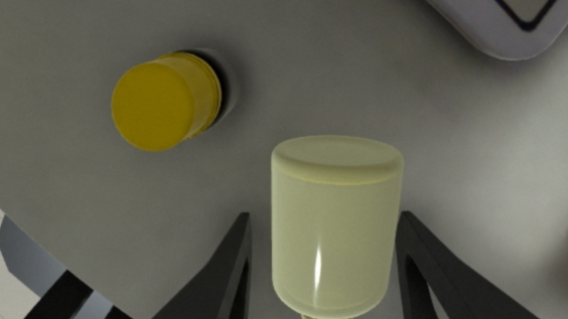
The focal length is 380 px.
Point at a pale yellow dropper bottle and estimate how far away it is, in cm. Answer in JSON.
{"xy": [346, 260], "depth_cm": 10.3}
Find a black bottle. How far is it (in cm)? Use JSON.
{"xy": [231, 76], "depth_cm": 10.8}
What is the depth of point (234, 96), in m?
0.112
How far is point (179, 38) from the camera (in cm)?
12.3
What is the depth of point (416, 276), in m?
0.120
